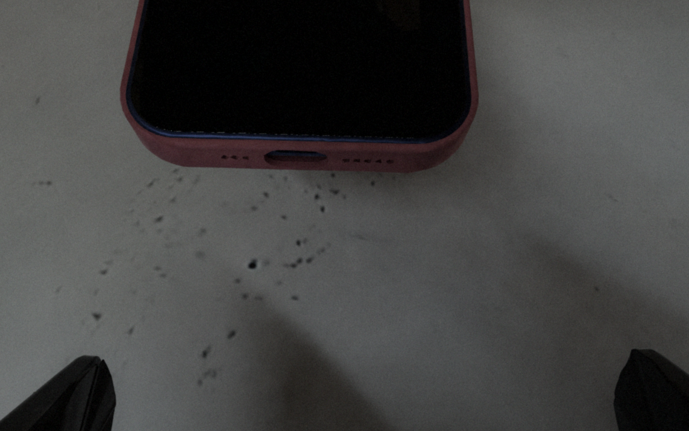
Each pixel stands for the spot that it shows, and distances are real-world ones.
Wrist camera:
The distance of the point at (461, 67) from the point at (320, 177) is about 8.7 cm.
In this image, the depth of the point at (461, 67) is roughly 11.5 cm.
The point at (487, 238) appears at a camera distance of 18.5 cm.
Measured from the camera, the point at (320, 177) is 19.3 cm away.
